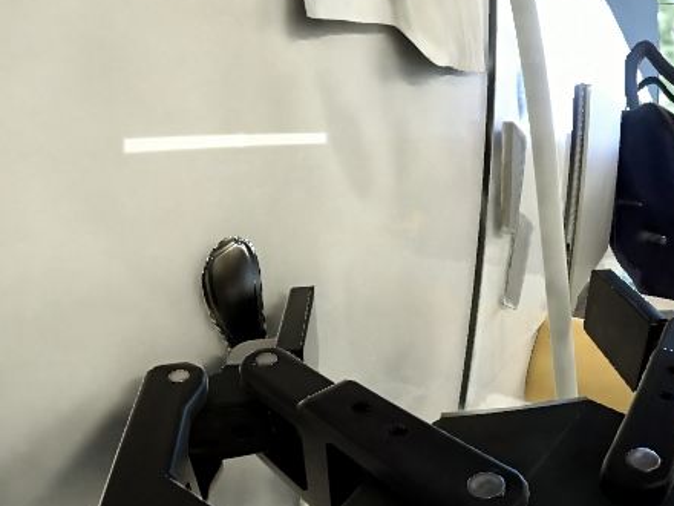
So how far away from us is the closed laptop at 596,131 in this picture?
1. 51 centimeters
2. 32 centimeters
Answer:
1. 51 centimeters
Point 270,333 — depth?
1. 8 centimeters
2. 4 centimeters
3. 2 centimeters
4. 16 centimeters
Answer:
4. 16 centimeters
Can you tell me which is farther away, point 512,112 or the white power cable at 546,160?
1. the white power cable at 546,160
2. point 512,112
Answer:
2. point 512,112
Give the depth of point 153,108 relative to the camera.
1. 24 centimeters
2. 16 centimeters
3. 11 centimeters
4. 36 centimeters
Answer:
3. 11 centimeters
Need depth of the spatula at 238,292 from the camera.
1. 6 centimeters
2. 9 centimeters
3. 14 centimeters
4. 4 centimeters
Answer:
3. 14 centimeters
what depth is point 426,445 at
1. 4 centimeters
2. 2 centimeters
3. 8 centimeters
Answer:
3. 8 centimeters
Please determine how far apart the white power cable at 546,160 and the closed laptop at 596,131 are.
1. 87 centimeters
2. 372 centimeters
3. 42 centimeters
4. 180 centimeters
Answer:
3. 42 centimeters
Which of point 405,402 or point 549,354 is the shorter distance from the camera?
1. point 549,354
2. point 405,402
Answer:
2. point 405,402
